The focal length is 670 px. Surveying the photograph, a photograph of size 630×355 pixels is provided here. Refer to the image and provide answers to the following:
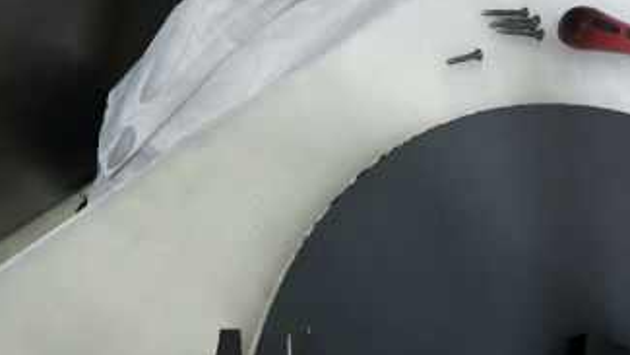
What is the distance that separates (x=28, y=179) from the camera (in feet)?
3.168

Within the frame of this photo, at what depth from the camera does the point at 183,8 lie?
2.114 ft

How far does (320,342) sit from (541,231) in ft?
0.459

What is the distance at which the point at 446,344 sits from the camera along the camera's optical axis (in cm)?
32.3

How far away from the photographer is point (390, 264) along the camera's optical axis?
0.331 meters

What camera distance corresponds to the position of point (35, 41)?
0.706 metres

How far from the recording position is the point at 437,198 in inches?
13.98

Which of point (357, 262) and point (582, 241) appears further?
point (582, 241)

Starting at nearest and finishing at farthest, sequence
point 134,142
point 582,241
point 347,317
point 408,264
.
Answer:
point 347,317 < point 408,264 < point 582,241 < point 134,142

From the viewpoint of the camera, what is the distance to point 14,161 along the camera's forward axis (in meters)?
0.889

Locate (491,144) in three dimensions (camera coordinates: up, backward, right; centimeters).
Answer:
(1.8, -38.1, 9.7)

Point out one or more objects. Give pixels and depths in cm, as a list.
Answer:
- red screwdriver [574,32]: 43.3 cm

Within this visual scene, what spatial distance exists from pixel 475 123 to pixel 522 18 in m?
0.103

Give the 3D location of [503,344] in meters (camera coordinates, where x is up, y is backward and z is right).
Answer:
(-0.080, -0.331, 0.090)

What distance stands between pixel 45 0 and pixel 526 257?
1.763 ft

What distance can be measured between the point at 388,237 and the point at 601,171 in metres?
0.143

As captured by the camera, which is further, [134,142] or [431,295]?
[134,142]

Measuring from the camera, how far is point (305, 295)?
31.1cm
